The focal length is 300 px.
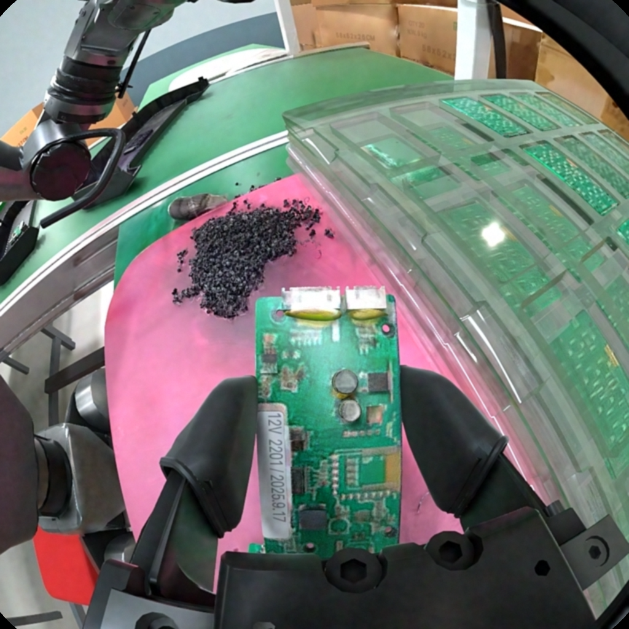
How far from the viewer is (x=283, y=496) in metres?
0.085

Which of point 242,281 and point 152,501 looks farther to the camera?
point 242,281

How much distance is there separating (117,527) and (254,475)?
25.7 centimetres

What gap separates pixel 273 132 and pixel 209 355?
1.204 feet

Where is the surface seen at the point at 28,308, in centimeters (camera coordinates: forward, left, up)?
(35.0, 49.7, 1.0)

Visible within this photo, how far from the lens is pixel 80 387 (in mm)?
314

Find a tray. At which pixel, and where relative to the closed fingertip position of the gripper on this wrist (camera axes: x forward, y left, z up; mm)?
(445,195), offset (82, -88, 105)

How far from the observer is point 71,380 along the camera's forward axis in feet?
3.217

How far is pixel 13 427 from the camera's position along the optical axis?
0.147m

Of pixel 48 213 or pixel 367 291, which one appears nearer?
pixel 367 291

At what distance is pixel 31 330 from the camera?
38.2 centimetres

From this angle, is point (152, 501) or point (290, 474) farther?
point (152, 501)

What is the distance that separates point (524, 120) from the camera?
22.5 centimetres

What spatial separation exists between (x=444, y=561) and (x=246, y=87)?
84.2cm

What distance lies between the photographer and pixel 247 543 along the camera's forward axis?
14.1cm

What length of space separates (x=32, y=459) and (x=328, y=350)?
0.290 metres

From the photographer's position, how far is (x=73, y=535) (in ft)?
1.344

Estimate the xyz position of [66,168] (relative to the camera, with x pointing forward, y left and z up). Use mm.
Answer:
(172, 214, 126)
